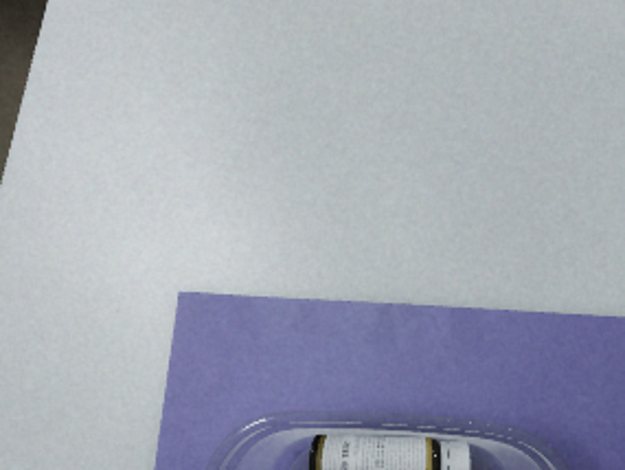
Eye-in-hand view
Input: what depth is point (x=612, y=218) at
No need to be exact. Tell me briefly.
Output: It's 0.22 m away.
Input: Point (x=259, y=75) closer than point (x=555, y=115)? Answer yes or no.
Output: No
Input: Give me the direct distance from point (x=612, y=218) to point (x=601, y=400). No need to be exact. Tell me briefly.
Output: About 0.11 m.
Input: Between point (x=448, y=181) and point (x=601, y=400), which is at greater depth? Tell me briefly.
Output: point (x=448, y=181)
